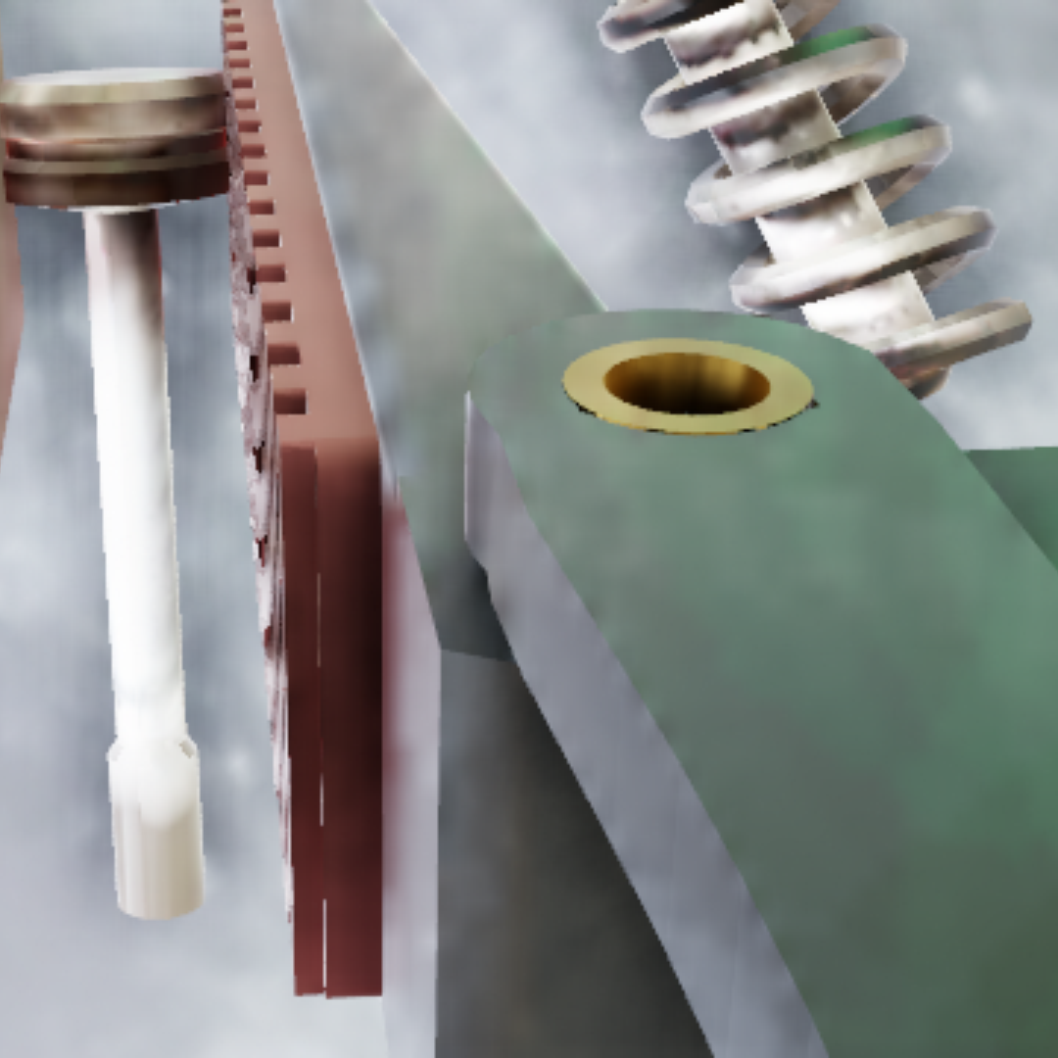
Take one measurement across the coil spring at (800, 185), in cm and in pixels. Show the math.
Actual span: about 1.5 cm
Opposite edges: (720, 226), (935, 117)
Span in the image = sqrt((935 - 720)^2 + (226 - 117)^2) = 241 px
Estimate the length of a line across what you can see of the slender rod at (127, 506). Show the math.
Actual span: about 5.6 cm
Opposite edges: (110, 70), (145, 919)
Span in the image = sqrt((145 - 110)^2 + (919 - 70)^2) = 850 px
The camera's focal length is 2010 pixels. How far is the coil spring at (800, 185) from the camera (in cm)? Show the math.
Depth = focal length * actual span / span in the image = 2010 * 1.5 / 241 = 12.5 cm
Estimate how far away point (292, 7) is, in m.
0.112
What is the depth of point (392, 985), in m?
0.065
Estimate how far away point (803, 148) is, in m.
0.130
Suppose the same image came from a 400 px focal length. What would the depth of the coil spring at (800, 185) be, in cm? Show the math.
Depth = focal length * actual span / span in the image = 400 * 1.5 / 241 = 2.5 cm
